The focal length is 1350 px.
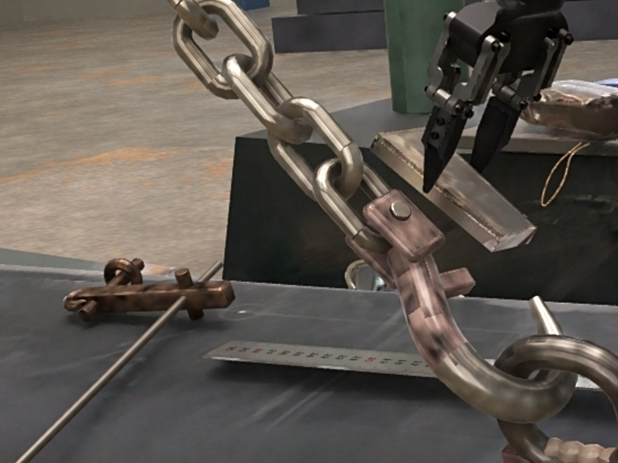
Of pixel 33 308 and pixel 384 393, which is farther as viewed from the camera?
pixel 33 308

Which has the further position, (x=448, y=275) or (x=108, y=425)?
(x=108, y=425)

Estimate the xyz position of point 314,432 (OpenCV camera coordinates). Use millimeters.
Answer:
(2, 88, 592)

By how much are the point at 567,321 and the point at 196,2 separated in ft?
0.85

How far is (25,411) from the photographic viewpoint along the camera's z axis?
66.8 centimetres

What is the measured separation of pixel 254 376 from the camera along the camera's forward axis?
64.6 centimetres

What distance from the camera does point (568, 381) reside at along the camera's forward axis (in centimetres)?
46.9

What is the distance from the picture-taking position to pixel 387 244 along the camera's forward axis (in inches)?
19.00

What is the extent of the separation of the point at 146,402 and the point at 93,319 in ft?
0.38

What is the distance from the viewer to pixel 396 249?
1.568 feet

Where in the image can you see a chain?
[407,261]

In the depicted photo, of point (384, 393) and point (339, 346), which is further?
point (339, 346)

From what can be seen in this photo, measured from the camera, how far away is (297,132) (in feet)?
1.62

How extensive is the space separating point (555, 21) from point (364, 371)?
319mm

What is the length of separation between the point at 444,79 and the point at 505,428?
1.254ft

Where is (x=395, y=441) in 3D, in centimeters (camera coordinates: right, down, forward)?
(3.7, 8.9, 57.1)

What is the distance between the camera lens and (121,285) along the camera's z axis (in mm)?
743

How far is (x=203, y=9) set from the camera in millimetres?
510

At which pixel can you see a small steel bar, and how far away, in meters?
[459, 178], 0.885 meters
